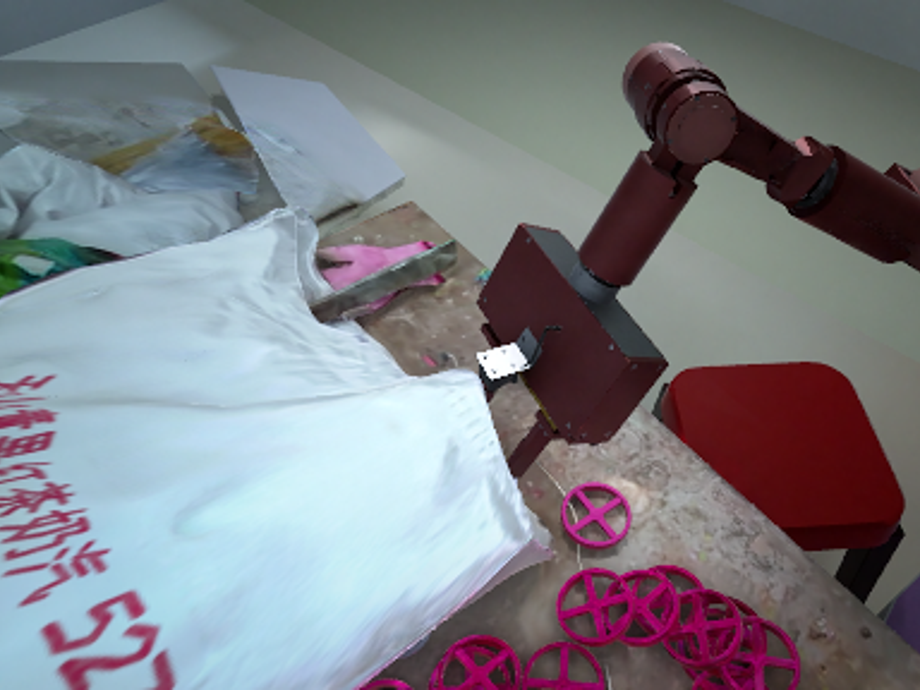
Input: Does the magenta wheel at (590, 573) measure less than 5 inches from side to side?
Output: yep
